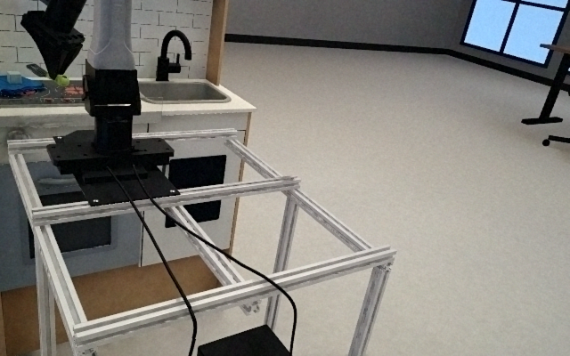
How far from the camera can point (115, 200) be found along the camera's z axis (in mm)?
733

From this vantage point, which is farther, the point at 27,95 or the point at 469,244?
the point at 469,244

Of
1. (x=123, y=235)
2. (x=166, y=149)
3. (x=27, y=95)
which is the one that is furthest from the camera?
(x=123, y=235)

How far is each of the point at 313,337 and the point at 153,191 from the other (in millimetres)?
922

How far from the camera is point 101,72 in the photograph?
2.482ft

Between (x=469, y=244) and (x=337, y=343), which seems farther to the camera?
(x=469, y=244)

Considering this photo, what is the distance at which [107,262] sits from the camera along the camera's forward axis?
48.55 inches

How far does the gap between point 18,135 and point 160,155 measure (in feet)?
1.12

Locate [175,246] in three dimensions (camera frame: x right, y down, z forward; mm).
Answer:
(-303, 190, 1336)

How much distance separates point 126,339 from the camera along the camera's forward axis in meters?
1.38

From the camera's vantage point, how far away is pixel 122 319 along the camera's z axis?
523 millimetres

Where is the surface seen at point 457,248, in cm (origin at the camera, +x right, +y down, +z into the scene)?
(77.3, 31.8, 217.7)

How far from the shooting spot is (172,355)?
135.2 cm

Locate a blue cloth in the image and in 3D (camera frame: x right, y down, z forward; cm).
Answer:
(5, 84), at (-62.2, -20.7, 107.9)

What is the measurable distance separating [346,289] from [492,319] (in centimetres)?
53.6

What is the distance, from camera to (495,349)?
1.60 meters

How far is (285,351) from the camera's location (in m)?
0.95

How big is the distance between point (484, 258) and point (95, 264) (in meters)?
1.64
